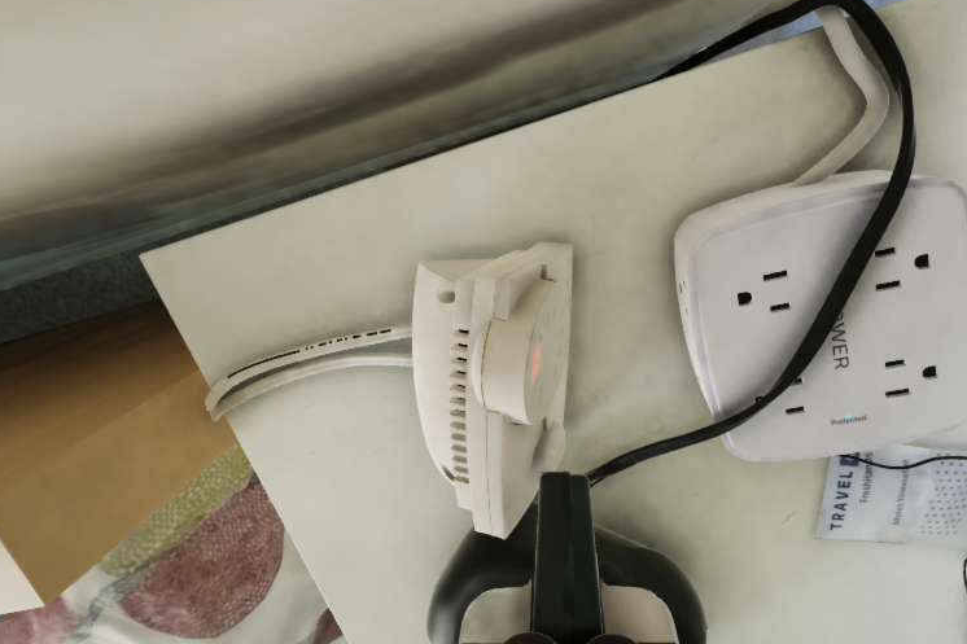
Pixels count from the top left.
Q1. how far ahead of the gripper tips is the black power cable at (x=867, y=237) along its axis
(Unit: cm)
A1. 6.4 cm.

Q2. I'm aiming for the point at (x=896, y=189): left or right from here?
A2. Right.

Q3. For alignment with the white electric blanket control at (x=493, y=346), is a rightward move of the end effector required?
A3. Nope.

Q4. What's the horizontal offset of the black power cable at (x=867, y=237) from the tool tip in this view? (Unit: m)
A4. Right: 0.103 m.

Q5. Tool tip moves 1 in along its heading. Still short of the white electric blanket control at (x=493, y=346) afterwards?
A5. Yep.

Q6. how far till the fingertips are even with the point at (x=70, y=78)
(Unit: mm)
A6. 48 mm.

